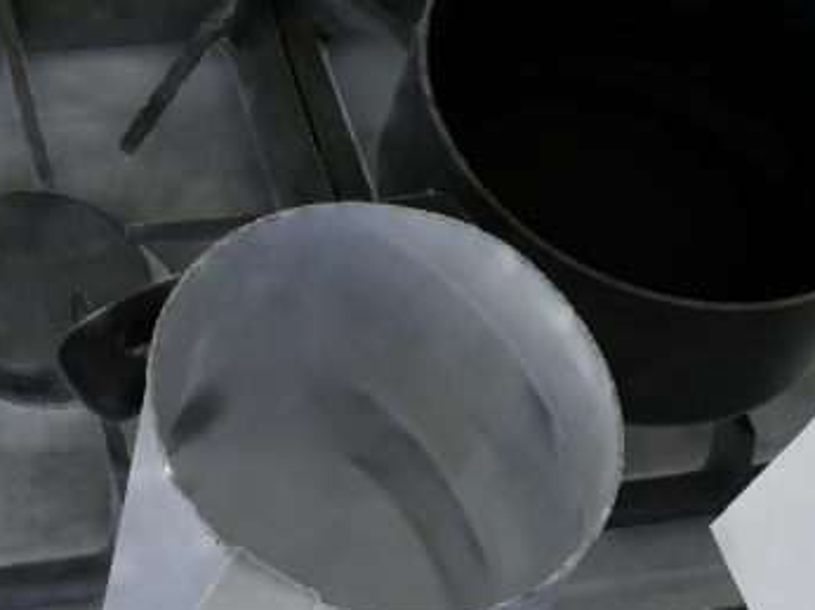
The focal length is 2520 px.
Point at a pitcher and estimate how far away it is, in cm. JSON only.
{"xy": [349, 453], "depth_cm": 77.5}
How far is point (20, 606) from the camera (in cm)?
83.1
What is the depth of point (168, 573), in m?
0.653
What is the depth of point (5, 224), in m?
0.922
